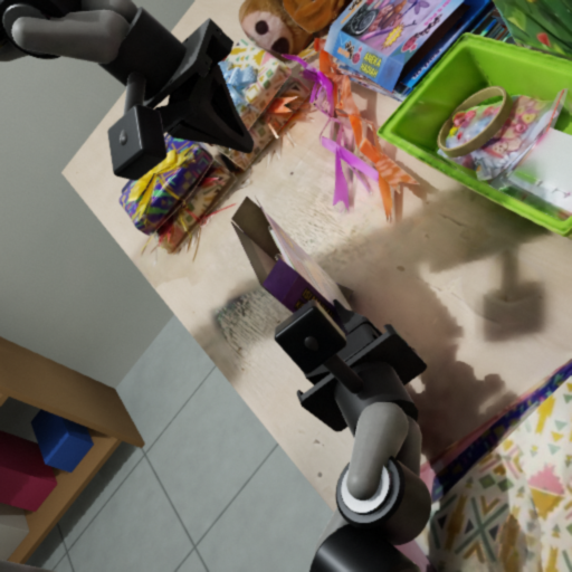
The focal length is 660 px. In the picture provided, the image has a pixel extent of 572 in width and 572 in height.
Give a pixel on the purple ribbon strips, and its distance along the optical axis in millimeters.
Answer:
(340, 190), 801 millimeters

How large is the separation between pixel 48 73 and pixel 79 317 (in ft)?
2.530

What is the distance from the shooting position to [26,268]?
1.979 m

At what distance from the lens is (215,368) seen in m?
2.054

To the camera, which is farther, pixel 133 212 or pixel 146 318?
pixel 146 318

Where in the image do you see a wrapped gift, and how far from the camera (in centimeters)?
[205,190], 96.4 centimeters

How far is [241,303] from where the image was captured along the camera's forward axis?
0.844 meters

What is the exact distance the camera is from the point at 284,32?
99.2 cm

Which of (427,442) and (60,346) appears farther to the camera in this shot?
(60,346)

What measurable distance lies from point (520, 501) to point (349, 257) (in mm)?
339

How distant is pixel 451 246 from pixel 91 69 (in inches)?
57.60

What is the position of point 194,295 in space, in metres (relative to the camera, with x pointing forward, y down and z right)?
(0.914, 0.013, -0.127)

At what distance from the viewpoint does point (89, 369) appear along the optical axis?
2.245m

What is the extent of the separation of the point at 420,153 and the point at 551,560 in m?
0.396

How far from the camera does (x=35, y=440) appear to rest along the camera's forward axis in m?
2.259

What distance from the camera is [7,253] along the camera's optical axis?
193.0 centimetres

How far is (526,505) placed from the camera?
0.508 meters

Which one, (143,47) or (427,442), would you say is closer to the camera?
(143,47)

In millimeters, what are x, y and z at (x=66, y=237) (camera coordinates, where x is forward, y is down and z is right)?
(2000, -148, -668)
